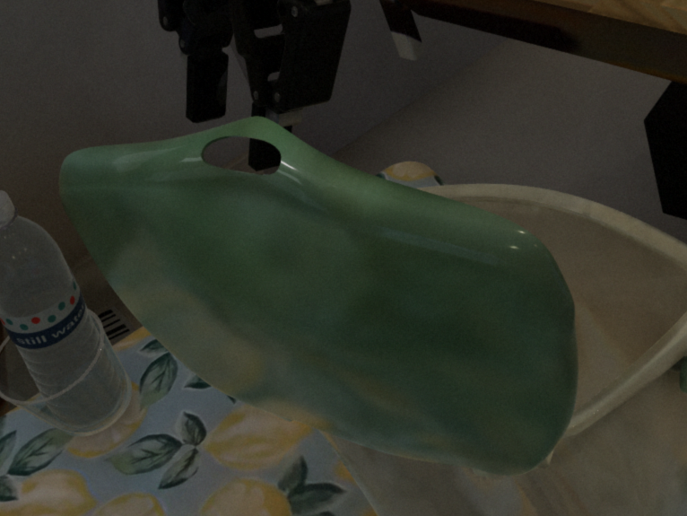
Estimate how far the clear plastic cup at (103, 397) lies from pixel (599, 246) in the physical scene.
Options: 44.2 centimetres | 78.5 centimetres | 24.9 centimetres
Answer: 44.2 centimetres
Estimate how far pixel (673, 274) lies from pixel (364, 443) in the physical scene.
Options: 21.4 centimetres | 7.6 centimetres | 12.8 centimetres
Answer: 21.4 centimetres
Estimate how far pixel (243, 311) lies from pixel (491, 239) in the physical scene.
Options: 25.3 centimetres | 13.6 centimetres
Answer: 13.6 centimetres
